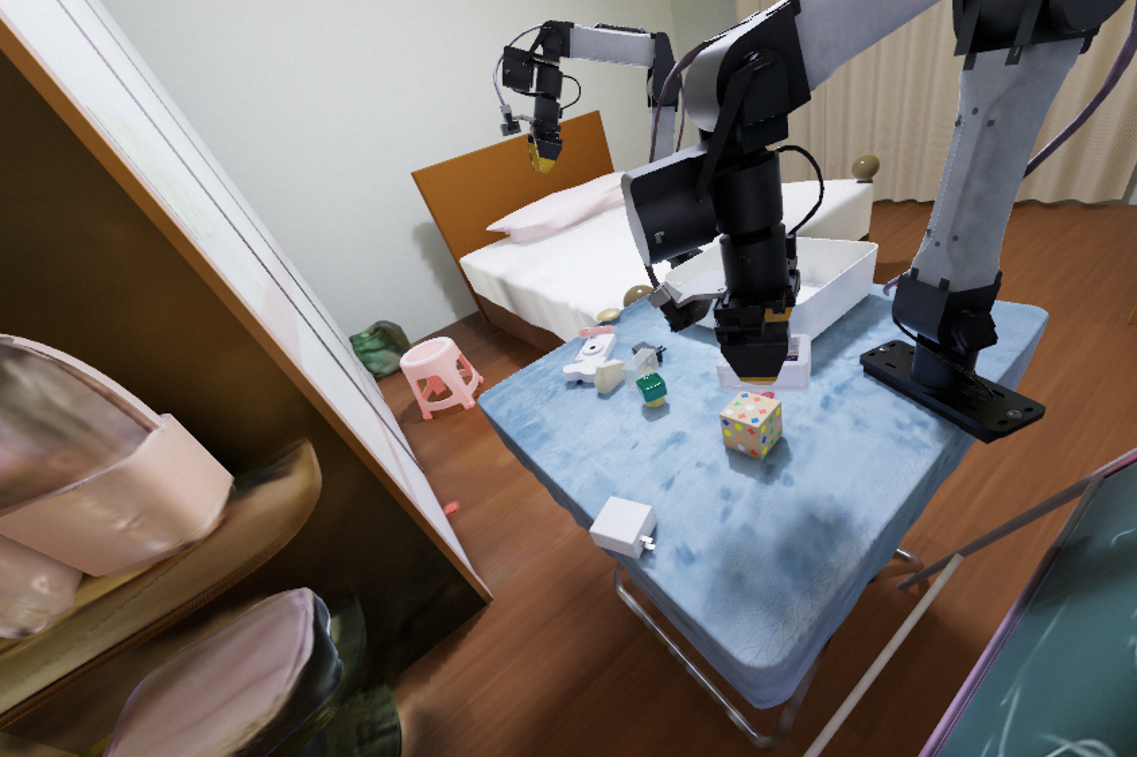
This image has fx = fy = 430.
(1) In this image, is the brown patterned cube at x=741, y=424 narrower than 0.05 metres?
[a] No [b] Yes
Solution: a
(2) Set the gripper width for the white power adapter at x=620, y=517: how wide is it?
[a] 0.119 metres [b] 0.227 metres [c] 0.062 metres
Solution: c
(3) What's the camera's distance to the brown patterned cube at x=741, y=424?
[a] 0.518 metres [b] 0.338 metres
Solution: a
(4) Work out how far the white power adapter at x=620, y=517 is from the camera's viewpoint.
[a] 0.264 metres [b] 0.481 metres [c] 0.145 metres [d] 0.079 metres
Solution: b
